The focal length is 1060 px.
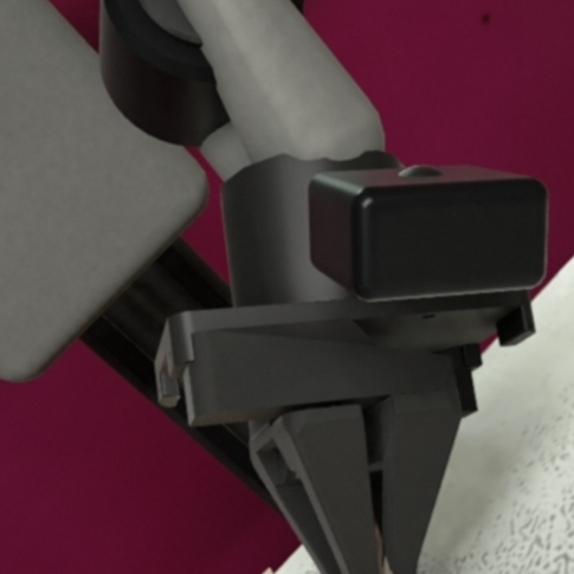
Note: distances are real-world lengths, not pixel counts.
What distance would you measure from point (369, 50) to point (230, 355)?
1072 mm

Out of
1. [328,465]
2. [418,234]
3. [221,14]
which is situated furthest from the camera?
[221,14]

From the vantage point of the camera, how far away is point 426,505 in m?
0.279

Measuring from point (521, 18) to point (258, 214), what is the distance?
1149mm

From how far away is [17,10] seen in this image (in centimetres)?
54.9

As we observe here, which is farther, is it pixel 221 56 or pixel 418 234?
pixel 221 56

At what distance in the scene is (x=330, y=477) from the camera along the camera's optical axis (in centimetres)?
27.3

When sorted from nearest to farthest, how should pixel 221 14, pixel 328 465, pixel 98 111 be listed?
pixel 328 465, pixel 221 14, pixel 98 111

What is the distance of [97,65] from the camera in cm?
57.7

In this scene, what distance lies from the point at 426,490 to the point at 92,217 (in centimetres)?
35.5

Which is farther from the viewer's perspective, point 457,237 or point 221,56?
point 221,56

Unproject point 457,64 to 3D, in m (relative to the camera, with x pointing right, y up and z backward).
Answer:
(0.212, 0.274, -1.345)

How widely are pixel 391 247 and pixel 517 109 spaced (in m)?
1.238

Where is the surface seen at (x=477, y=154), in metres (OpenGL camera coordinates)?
(0.247, 0.170, -1.389)

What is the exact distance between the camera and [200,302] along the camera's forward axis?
29.60 inches

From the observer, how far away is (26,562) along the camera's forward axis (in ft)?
4.226

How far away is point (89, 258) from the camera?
1.954 ft

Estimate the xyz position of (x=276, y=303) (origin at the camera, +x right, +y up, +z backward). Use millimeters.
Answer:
(-3, -5, -293)

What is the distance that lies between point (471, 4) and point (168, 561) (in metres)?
0.800

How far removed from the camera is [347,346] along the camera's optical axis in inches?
11.11

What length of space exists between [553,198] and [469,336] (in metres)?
1.176

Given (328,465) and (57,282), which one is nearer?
(328,465)

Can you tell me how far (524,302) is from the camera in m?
0.293
